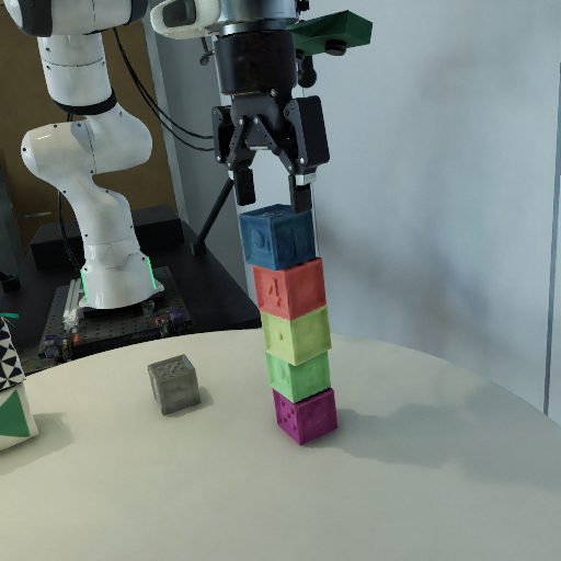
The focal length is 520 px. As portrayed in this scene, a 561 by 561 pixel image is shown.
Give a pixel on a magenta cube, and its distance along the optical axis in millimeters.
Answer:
(320,418), 608 millimeters

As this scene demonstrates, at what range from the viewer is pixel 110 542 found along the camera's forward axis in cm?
49.7

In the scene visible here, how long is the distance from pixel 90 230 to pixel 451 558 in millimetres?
911

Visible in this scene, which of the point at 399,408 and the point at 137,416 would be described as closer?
the point at 399,408

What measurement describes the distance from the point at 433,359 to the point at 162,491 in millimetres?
413

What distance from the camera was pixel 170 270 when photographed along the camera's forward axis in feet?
4.954

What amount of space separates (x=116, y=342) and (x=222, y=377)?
0.370 m

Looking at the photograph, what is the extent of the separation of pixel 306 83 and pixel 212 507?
2.321 feet

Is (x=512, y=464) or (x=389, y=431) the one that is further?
(x=389, y=431)

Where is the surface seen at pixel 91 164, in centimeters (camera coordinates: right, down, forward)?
(-38.1, -23.3, 105.5)

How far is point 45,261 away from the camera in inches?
65.99

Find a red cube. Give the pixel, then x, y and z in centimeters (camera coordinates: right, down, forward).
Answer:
(307, 290), at (2.8, 1.1, 54.5)

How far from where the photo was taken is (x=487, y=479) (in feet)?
1.695

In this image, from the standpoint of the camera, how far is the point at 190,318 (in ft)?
3.611

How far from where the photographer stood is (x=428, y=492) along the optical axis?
20.05 inches

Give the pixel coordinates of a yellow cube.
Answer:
(304, 345)

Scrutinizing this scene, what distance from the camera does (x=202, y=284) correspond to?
1.350 meters

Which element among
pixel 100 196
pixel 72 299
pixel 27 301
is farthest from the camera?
pixel 27 301

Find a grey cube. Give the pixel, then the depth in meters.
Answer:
[167,381], 0.691 meters

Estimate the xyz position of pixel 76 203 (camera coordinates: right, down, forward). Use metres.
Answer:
(-0.419, -0.158, 1.073)

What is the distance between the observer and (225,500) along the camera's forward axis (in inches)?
20.99
